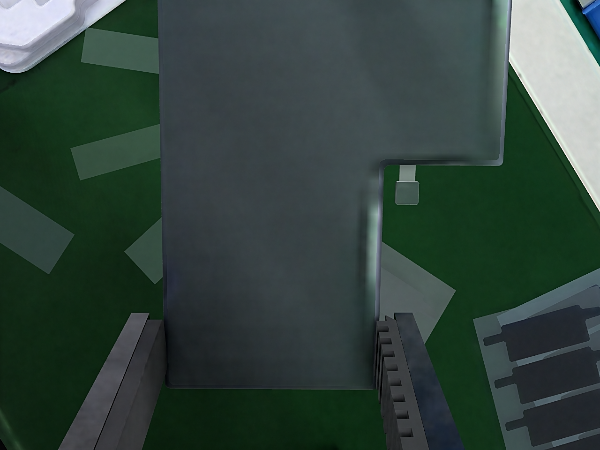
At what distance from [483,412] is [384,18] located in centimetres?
24.1

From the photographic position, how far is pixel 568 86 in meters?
0.32

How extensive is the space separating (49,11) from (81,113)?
4.7 centimetres

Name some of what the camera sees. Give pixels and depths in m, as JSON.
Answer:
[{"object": "clear film strip", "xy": [86, 154], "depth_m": 0.295}]

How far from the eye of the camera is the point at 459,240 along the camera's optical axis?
1.020 feet

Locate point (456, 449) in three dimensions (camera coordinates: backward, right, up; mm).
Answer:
(-92, 23, -32)

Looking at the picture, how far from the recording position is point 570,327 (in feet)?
1.01

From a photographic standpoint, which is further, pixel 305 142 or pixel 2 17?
pixel 2 17

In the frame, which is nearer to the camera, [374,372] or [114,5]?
[374,372]

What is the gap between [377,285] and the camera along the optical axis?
12.6cm

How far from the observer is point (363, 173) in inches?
4.85

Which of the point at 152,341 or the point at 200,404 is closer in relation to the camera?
the point at 152,341

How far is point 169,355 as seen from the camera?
0.13m

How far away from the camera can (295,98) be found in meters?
0.12

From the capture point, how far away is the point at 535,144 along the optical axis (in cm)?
31.6

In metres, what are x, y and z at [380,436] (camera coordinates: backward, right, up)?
(-0.305, 0.039, -0.101)
